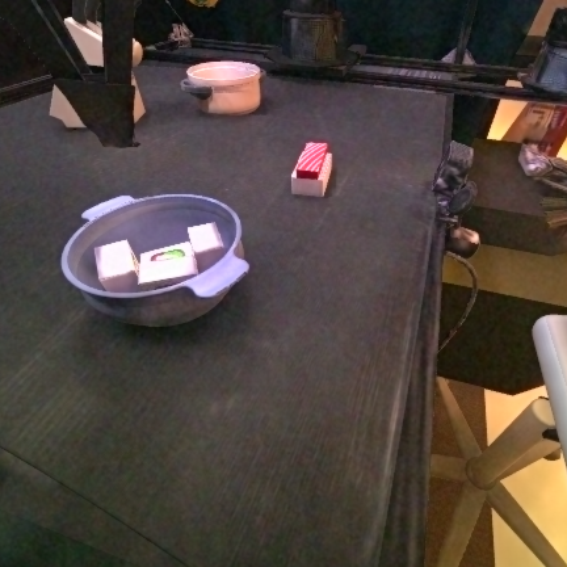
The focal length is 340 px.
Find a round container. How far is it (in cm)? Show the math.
Location: (214, 84)
Edge pixels: (182, 89), (259, 89)
Size in the image = 259 - 182 = 77 px
Real size ~ 12.1 cm
Depth = focal length * real size / size in the image = 340 * 12.1 / 77 = 53.4 cm
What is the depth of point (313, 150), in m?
0.404
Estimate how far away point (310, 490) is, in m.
0.177
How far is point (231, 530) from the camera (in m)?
0.164
